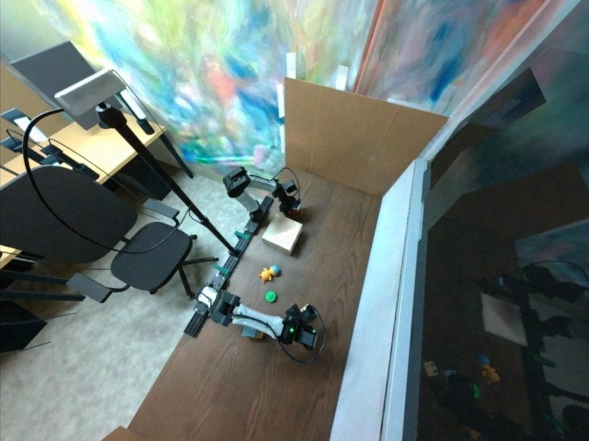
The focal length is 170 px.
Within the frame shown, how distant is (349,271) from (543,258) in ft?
2.521

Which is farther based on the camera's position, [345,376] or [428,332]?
[345,376]

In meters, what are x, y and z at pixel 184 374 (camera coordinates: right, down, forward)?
(-0.508, 0.709, 0.801)

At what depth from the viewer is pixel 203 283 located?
167.3cm

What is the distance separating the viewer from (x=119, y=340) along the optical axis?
1448 millimetres

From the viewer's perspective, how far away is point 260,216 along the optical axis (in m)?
1.128

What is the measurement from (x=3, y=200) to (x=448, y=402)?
1.794 m

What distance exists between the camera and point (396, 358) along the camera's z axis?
541mm

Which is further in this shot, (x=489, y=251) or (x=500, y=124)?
(x=500, y=124)

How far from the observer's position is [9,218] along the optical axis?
82.5cm

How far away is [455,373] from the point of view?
0.390 metres

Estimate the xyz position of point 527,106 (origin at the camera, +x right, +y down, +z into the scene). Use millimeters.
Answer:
(622, -305, 465)

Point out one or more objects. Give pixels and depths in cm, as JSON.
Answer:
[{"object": "white box", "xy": [281, 240], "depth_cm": 100.6}]

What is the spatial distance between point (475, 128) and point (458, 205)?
0.315 metres

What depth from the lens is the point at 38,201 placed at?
888 mm

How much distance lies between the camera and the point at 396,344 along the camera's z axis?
0.558m

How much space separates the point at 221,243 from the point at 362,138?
1626mm

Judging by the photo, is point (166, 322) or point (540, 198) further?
point (166, 322)
